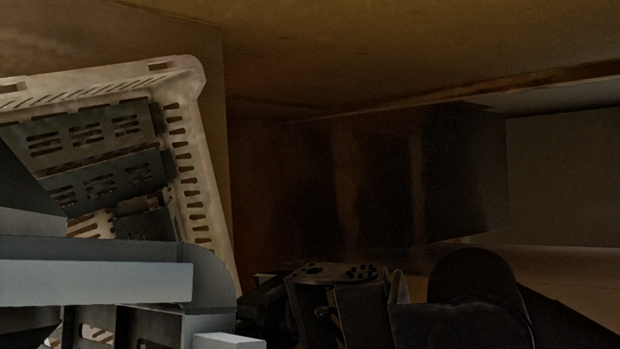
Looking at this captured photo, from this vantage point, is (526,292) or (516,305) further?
(526,292)

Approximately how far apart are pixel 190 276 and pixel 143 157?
64.9cm

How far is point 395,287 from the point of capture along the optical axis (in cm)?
47.0

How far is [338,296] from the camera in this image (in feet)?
1.62

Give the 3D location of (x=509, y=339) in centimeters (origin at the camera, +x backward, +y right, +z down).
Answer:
(-41.5, 14.0, 11.5)

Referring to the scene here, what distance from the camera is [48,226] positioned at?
0.15m

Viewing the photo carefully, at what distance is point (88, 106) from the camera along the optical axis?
2.305 ft

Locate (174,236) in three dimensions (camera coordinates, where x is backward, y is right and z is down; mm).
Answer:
(-727, -166, 76)

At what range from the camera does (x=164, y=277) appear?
11.5cm

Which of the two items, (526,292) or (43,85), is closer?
(526,292)

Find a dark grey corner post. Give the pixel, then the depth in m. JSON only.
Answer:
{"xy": [142, 218], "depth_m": 0.710}

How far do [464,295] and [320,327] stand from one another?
0.17 metres

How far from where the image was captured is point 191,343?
5.39 inches

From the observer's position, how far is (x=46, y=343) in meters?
0.57

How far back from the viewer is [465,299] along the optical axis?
42.3cm

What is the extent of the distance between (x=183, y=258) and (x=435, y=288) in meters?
0.37

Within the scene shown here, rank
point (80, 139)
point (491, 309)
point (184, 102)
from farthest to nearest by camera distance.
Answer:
point (184, 102) > point (80, 139) > point (491, 309)

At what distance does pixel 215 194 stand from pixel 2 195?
64.9cm
